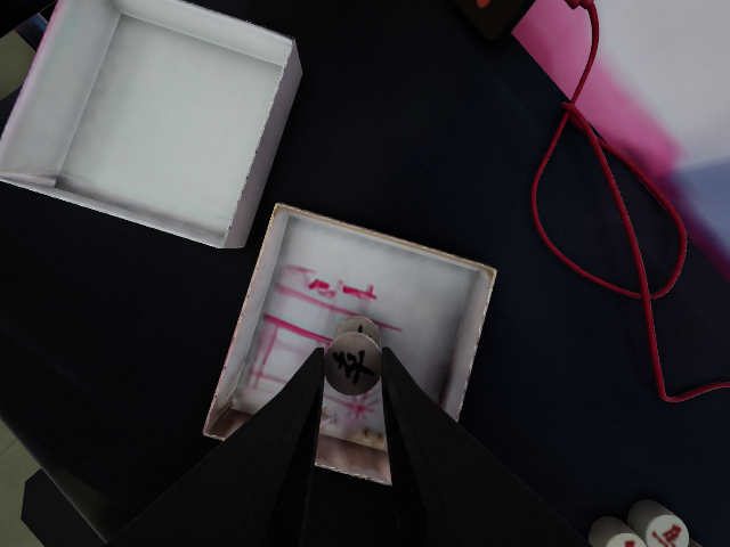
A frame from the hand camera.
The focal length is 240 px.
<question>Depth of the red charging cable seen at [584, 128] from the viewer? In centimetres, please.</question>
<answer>roughly 14.0 cm</answer>
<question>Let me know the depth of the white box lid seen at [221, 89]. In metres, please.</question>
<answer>roughly 0.150 m</answer>
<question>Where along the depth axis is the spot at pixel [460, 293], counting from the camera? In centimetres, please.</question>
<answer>roughly 14.5 cm</answer>
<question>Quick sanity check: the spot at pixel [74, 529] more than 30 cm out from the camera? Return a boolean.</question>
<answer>true</answer>
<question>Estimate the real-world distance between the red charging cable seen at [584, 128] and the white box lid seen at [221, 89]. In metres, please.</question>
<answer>roughly 0.221 m</answer>
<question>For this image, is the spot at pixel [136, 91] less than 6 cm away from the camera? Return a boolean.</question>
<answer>false</answer>
